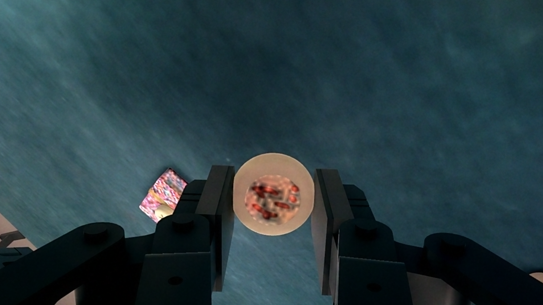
* **distance camera to the small cream disc at <282, 182>:** 15.3cm
* **the spot at pixel <413, 200> camera range:** 32.5cm
* **depth reading for the spot at pixel <375, 54>:** 26.8cm
* **the spot at pixel <121, 180> vs the spot at pixel <323, 65> depth delta:** 24.7cm
* **camera depth of the spot at pixel <468, 266>:** 10.2cm
